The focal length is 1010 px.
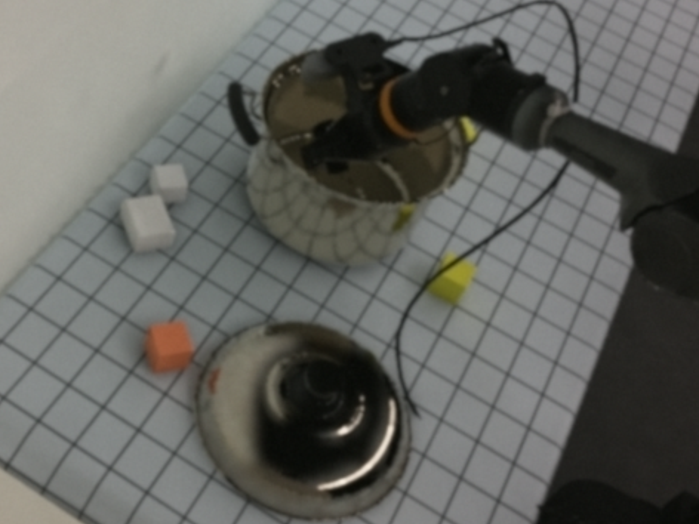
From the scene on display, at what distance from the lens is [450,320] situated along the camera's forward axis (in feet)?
3.55

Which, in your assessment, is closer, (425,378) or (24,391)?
(24,391)

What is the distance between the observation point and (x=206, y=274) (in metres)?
1.02

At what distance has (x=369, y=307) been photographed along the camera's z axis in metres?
1.06

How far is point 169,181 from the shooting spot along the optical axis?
1.04 metres

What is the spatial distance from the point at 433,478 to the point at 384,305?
193mm

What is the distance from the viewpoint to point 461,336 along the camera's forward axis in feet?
3.52

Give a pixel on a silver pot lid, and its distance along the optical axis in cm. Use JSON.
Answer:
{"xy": [305, 382], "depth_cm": 91.8}

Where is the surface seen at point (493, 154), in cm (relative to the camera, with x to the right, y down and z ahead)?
(17.1, -13.0, 126.4)

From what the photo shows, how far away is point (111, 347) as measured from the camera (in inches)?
36.78

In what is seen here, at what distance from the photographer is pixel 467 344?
107.0cm

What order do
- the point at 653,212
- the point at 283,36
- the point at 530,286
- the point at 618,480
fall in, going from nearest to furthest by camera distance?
the point at 653,212 → the point at 530,286 → the point at 283,36 → the point at 618,480

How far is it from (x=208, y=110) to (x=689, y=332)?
144.1 cm

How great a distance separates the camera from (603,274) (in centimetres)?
119.3

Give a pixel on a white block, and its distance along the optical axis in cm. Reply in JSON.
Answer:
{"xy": [159, 234], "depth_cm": 100.0}

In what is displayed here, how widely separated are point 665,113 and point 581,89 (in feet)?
0.38

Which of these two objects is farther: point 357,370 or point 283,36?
point 283,36

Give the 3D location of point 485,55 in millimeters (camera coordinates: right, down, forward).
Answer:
(113, -176, 889)

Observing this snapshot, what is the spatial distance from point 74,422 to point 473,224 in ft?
1.71
